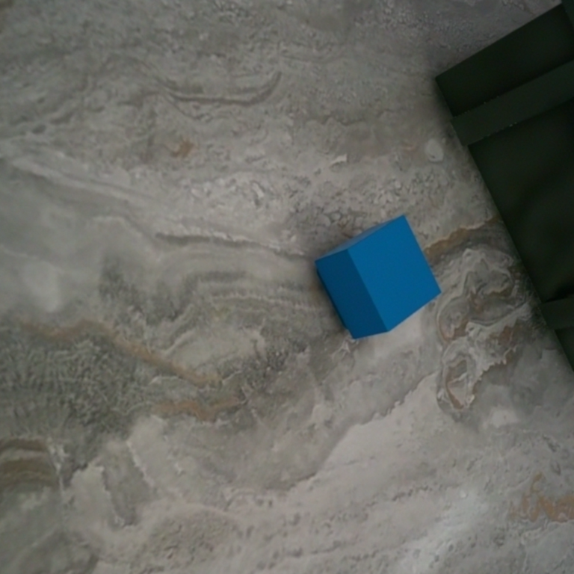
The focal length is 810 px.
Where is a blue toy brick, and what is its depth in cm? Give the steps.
Pixel: (373, 265)
Endpoints: (331, 303), (424, 257)
Apparent size = √((424 - 331)² + (303 - 257)²) = 104 px
True size ≈ 3.7 cm
Distance from the camera = focal length × true size / apparent size = 810 × 3.7 / 104 = 28.8 cm
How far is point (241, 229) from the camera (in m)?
0.276
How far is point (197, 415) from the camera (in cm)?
25.2
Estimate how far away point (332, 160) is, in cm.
30.7
